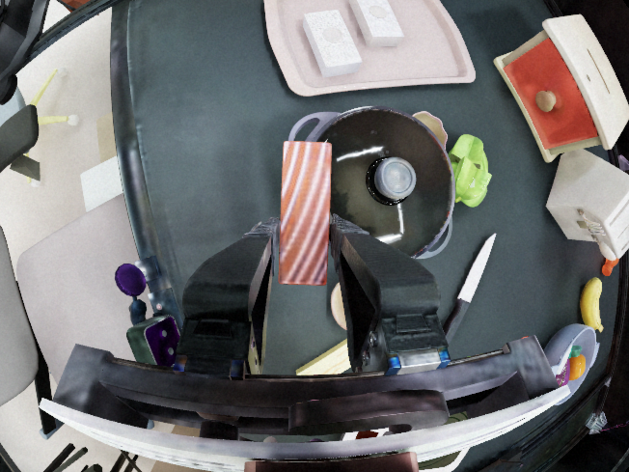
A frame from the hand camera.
Which of the yellow banana @ <591, 291> and the salmon slice @ <305, 193> is at the front, depth-wise?
That would be the salmon slice.

Tell me the distance between the wooden box @ <546, 89> and the yellow banana @ <591, 291>.
roughly 295 millimetres

Depth of the wooden box @ <546, 89> from the viewer?
It's roughly 210 millimetres from the lens.

Depth ordering question: the toy knife @ <452, 323> in front of the surface at <257, 329> relative to the camera? True or false?
false

What distance is the white block @ <367, 9> from the camera at?
219 millimetres from the camera.

Of the surface at <282, 196> and the surface at <397, 218>, which sits deeper in the scene?
The surface at <397, 218> is farther.

Give the depth of the surface at <418, 263> relative to the camera.
It's 88 millimetres away.

Tell me the distance between the surface at <257, 329> and the salmon slice @ <305, 193>.
My estimate is 72 millimetres.

